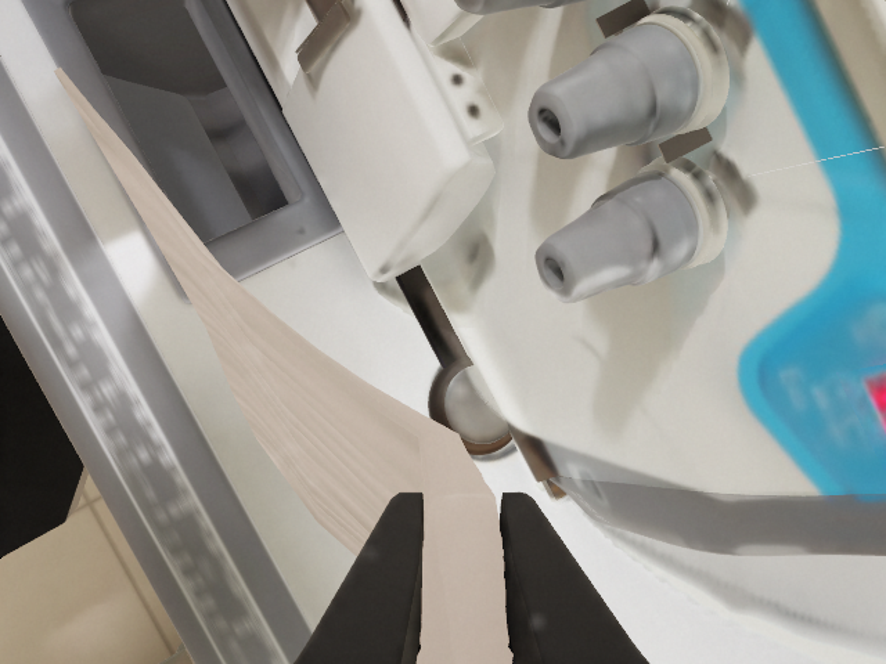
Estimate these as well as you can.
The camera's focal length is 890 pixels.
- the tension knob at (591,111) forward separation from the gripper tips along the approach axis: 10 cm
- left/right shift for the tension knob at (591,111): right: 3 cm
